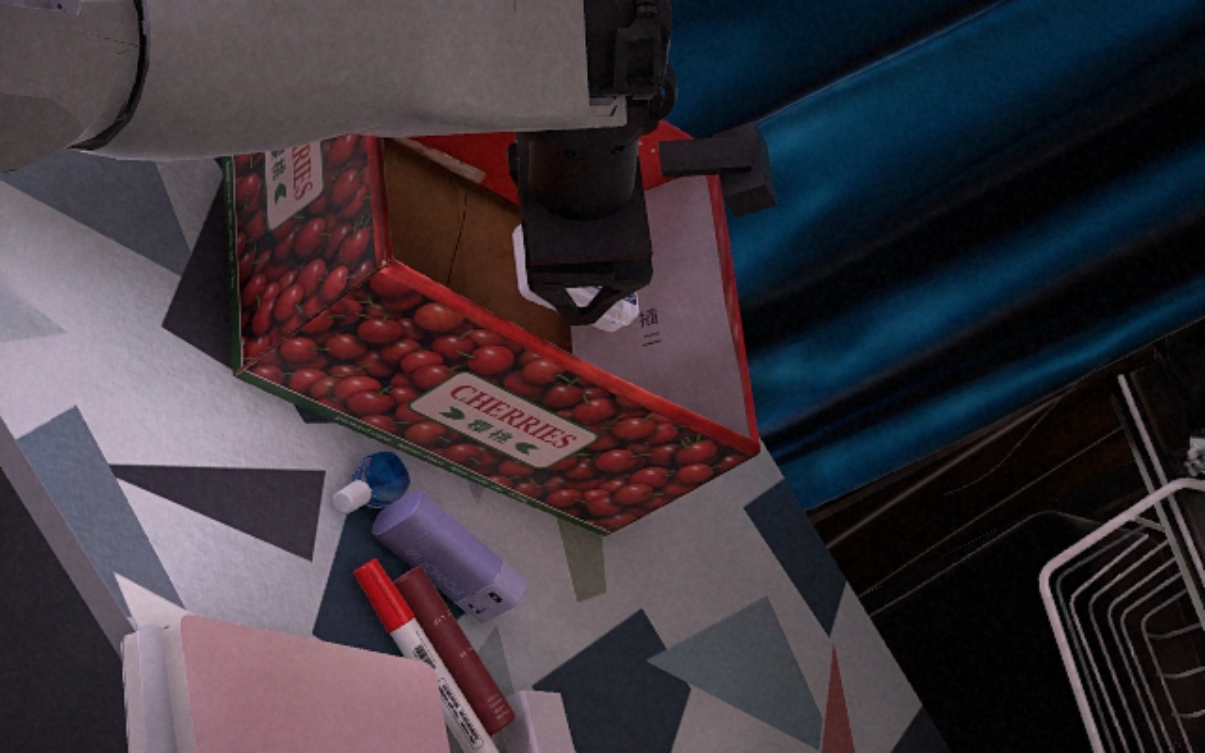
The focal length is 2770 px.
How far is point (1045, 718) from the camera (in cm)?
206.0
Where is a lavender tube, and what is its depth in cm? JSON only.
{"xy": [467, 558], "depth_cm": 147.2}
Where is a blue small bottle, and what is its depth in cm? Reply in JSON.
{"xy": [375, 471], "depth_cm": 147.6}
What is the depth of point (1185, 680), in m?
2.128
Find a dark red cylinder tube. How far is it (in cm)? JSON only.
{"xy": [494, 720], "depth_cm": 145.6}
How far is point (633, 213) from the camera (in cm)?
147.1
